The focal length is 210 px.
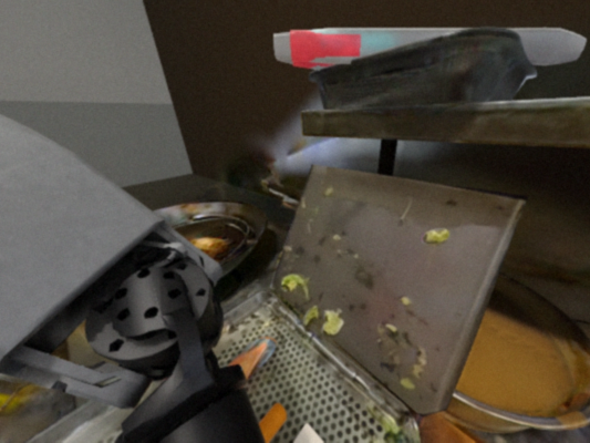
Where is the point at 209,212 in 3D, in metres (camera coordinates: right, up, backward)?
(-0.287, 0.034, -0.765)

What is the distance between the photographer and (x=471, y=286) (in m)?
0.198

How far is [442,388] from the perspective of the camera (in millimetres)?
204

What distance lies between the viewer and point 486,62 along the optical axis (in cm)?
12.9

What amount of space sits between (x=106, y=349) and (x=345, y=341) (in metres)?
0.262

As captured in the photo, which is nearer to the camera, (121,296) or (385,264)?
(121,296)

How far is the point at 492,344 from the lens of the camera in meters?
0.271

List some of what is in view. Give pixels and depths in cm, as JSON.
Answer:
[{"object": "flat rectangular panel", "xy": [409, 325], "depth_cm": 23.2}, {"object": "sausage", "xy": [269, 420], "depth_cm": 24.0}]

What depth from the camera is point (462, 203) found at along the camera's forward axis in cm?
21.0

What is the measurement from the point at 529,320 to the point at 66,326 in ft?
1.857

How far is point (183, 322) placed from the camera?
0.369 ft

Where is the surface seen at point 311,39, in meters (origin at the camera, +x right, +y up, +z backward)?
(0.018, 0.155, -0.174)

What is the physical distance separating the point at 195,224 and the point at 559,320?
86.8cm

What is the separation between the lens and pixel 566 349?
0.254 m

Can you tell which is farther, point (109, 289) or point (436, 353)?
point (436, 353)

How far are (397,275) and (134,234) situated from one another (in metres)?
0.262

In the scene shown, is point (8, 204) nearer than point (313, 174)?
Yes

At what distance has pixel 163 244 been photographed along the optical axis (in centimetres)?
15.3
